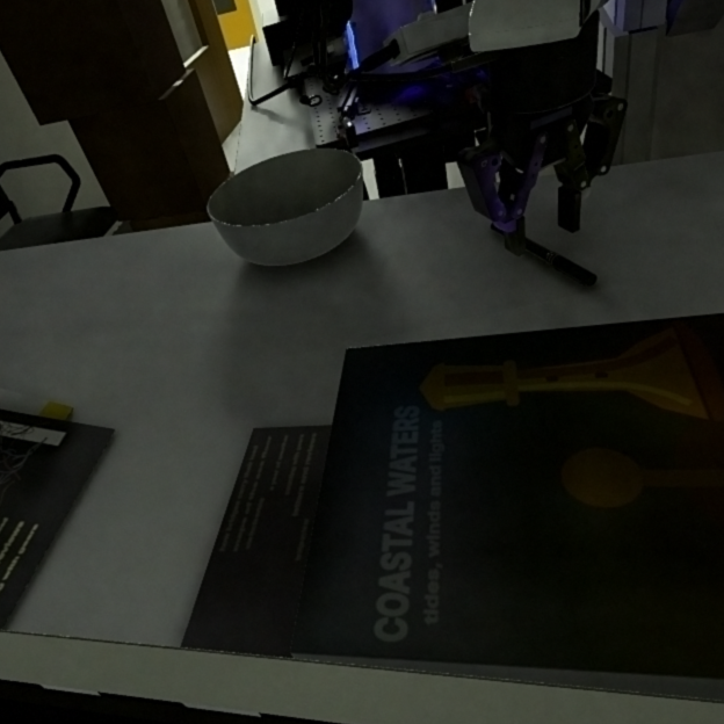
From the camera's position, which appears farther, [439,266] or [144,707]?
[439,266]

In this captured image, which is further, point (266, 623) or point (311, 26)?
point (311, 26)

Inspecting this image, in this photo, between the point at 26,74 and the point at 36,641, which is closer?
the point at 36,641

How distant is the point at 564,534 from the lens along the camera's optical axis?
10.38 inches

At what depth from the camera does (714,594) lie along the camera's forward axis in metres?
0.23

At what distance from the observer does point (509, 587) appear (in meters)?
0.25

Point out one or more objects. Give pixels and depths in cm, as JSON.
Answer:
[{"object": "white bowl", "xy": [245, 210], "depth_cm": 70.7}]

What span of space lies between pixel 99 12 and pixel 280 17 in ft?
1.73

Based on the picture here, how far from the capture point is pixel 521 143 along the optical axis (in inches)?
18.83

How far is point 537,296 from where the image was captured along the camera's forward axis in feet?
1.72

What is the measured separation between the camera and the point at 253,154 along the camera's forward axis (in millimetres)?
1061

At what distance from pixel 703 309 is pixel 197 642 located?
42.4 centimetres

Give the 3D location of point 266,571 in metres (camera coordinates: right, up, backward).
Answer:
(-0.059, -0.127, -0.358)

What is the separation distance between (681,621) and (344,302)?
401mm

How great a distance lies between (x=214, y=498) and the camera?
0.42 meters

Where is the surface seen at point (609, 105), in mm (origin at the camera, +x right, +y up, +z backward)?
(189, 198, -494)

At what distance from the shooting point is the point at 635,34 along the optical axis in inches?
49.84

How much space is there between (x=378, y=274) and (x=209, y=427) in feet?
0.76
